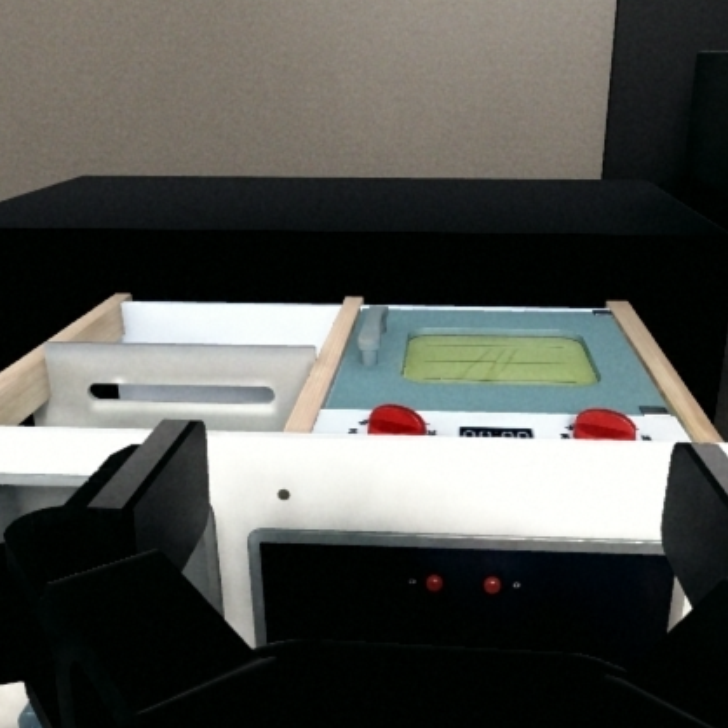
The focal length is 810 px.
Question: How far is it, along the gripper's heading, from the fingertips to the point at (498, 528)?
Answer: ~0.31 m

Question: how much sideways and how much vertical for the gripper to target the point at (298, 617)
Answer: Left: 0.09 m / down: 0.26 m

Question: For the point at (63, 453), what's the left/right correction for the gripper?
Answer: Left: 0.23 m

